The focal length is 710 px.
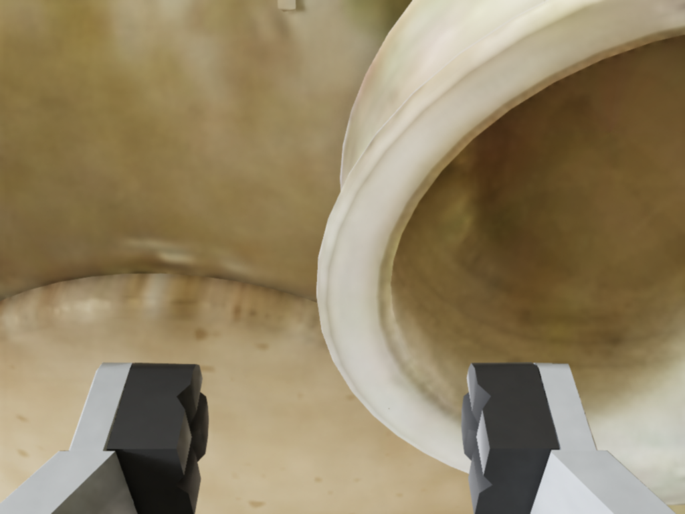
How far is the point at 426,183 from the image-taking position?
116 millimetres

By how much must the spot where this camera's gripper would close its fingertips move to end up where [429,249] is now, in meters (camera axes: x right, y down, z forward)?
(0.025, -0.022, 0.074)

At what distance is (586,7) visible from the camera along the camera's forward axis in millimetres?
94

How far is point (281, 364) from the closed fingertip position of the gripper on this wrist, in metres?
0.119

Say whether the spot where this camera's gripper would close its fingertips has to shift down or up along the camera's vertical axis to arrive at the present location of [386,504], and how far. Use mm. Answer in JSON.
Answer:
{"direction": "down", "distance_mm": 76}

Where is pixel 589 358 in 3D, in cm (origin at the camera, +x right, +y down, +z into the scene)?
(6.9, 2.8, 19.9)

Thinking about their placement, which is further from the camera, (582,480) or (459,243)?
(459,243)

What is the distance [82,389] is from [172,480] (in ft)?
0.512

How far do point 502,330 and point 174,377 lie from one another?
11.9cm

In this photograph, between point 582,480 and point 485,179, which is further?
point 485,179

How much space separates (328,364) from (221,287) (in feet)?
0.140

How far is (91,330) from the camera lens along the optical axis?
0.227 meters

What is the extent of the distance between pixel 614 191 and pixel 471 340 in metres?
0.056

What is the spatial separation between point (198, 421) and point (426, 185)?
5.3 centimetres

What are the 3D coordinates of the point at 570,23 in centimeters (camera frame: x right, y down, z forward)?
(3.1, -3.2, 9.6)

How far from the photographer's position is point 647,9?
95 millimetres

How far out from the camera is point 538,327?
7.95 inches

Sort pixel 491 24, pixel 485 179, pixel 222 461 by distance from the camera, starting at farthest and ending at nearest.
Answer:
pixel 222 461, pixel 485 179, pixel 491 24

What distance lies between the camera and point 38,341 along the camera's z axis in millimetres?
231

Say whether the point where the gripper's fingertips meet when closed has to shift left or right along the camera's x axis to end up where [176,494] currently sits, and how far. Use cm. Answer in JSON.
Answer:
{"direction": "left", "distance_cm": 2.3}

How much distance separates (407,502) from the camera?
27.7 centimetres

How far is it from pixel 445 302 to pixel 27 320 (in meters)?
0.135

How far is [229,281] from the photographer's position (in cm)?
22.9

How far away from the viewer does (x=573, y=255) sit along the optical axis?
0.199 metres

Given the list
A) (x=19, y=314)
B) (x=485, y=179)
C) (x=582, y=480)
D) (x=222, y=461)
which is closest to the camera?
(x=582, y=480)

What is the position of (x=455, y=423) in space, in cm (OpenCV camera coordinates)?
(2.5, 3.7, 15.8)
